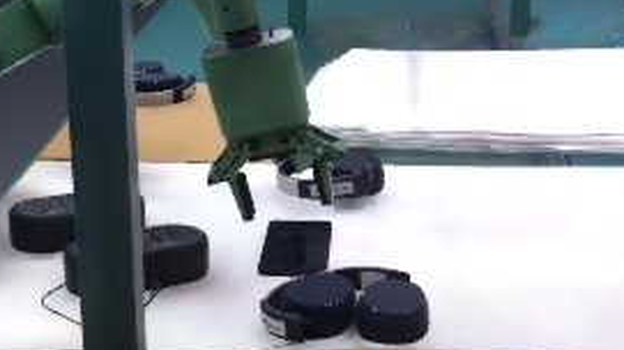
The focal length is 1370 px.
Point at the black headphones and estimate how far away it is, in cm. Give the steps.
Location: (323, 295)
Endpoints: (260, 306), (428, 306)
Size in pixels = 428 - 260 = 168 px
Physical size ≈ 17.1 cm
Distance = focal length · physical size / size in pixels = 1370 · 17.1 / 168 = 139.4 cm
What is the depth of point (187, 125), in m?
2.16
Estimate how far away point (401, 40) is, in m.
2.78
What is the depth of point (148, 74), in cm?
232.9
